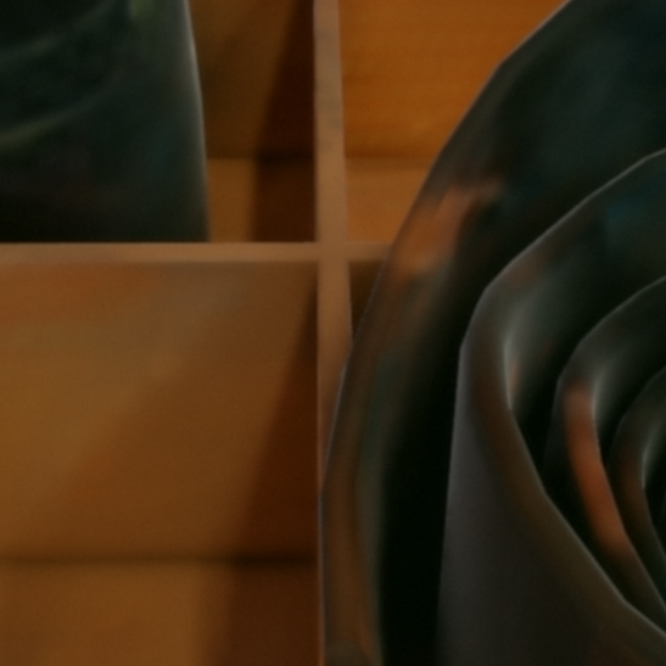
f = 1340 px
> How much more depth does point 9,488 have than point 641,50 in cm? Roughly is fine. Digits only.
4
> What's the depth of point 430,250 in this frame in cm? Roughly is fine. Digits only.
10
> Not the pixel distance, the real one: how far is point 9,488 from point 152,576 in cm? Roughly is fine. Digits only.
2
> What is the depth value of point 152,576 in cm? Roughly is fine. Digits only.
15
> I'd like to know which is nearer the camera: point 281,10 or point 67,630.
point 67,630
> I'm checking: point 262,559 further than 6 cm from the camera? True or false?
True
